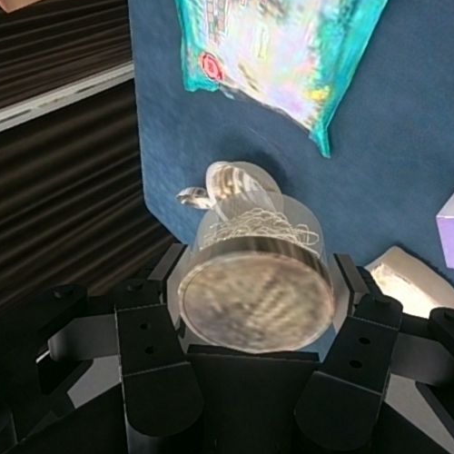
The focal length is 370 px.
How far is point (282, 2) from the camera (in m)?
0.303
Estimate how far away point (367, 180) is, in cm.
38.2
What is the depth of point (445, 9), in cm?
25.4
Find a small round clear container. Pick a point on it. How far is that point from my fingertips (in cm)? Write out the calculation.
Where the fingertips would meet: pixel (259, 272), depth ~ 15.4 cm
Small round clear container: pixel (251, 214), depth ~ 13.9 cm
Ahead = object depth - fingertip depth = 13.9 - 15.4 = -1.5 cm
Right of the fingertips ~ -0.3 cm
Down from the fingertips ~ -2.4 cm
Distance = sqrt(ahead**2 + right**2 + down**2) = sqrt((-1.5)**2 + (-0.3)**2 + (-2.4)**2) = 2.8 cm
